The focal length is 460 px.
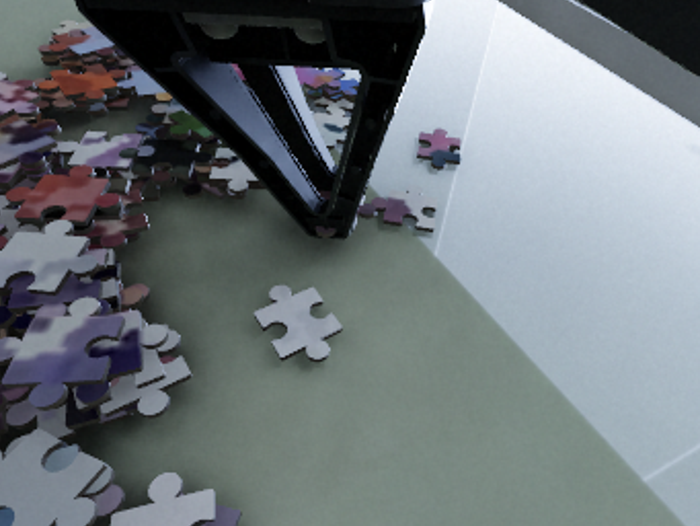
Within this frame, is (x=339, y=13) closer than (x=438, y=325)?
Yes

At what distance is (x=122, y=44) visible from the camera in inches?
4.18

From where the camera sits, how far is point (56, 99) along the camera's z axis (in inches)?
7.53

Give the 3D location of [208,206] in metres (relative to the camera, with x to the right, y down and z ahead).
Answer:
(-0.044, -0.019, 0.169)

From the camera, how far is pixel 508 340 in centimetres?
13.4

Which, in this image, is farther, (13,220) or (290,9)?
(13,220)

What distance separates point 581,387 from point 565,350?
0.013m

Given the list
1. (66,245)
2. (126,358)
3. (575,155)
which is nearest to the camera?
(126,358)

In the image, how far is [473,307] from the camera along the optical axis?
0.466 feet

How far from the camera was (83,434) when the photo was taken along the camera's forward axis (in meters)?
0.118

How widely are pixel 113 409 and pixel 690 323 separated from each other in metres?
0.170

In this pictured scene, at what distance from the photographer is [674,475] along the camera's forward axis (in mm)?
106

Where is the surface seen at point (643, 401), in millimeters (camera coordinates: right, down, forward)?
(87, 41, 120)

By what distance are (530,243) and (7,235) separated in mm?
160

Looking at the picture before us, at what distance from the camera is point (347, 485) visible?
108 millimetres

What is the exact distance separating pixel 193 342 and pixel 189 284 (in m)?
0.020

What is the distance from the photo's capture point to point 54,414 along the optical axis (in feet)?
0.389

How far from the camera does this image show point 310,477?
109 mm

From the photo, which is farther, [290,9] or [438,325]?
[438,325]

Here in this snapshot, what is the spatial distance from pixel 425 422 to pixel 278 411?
37mm

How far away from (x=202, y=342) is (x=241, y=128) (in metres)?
0.057

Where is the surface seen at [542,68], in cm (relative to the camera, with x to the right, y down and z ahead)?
(11.7, -11.5, 25.8)

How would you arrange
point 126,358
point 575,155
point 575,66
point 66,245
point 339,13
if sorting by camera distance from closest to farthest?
point 339,13 < point 126,358 < point 66,245 < point 575,155 < point 575,66
